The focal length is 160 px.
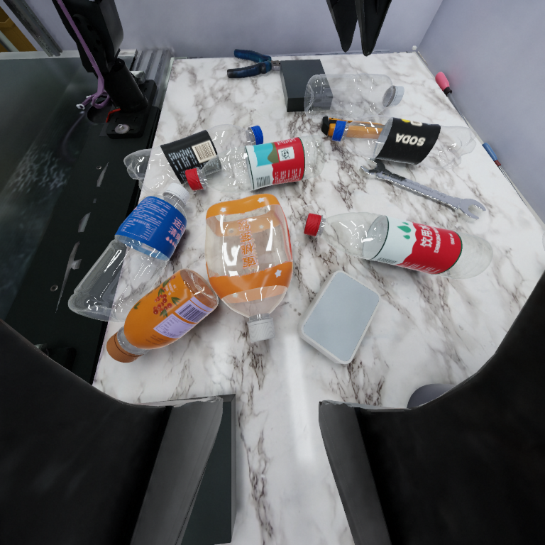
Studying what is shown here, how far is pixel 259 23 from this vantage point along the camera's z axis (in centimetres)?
45.7

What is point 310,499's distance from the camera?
0.17 meters

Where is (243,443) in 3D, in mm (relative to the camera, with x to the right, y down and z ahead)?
(-32, 193, 186)

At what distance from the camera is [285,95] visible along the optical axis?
1.257ft

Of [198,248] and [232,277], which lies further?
[198,248]

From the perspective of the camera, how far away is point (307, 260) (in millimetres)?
261

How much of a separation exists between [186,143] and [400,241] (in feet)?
1.13

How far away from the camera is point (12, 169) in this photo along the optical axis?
1.051 ft

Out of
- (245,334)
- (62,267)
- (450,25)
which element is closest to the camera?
(245,334)

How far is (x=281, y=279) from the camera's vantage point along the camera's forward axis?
193 millimetres

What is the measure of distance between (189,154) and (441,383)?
1.577 feet

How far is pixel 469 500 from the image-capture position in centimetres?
2.4

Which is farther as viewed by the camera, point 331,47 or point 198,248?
point 331,47

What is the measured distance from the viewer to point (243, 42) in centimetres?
48.4

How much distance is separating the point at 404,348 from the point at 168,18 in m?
0.93

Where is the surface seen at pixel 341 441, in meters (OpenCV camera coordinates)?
(0.026, 0.062, 0.061)

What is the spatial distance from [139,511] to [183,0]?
857mm

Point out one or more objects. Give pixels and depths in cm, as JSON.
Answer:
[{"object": "blue pliers", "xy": [270, 64], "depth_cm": 43.0}, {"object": "small orange plastic bottle", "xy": [157, 316], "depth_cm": 16.9}, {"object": "flat grey rectangular box", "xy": [340, 318], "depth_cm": 20.9}, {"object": "plastic soda bottle", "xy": [434, 155], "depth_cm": 29.1}, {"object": "large plastic bottle", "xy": [250, 252], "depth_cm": 20.3}]
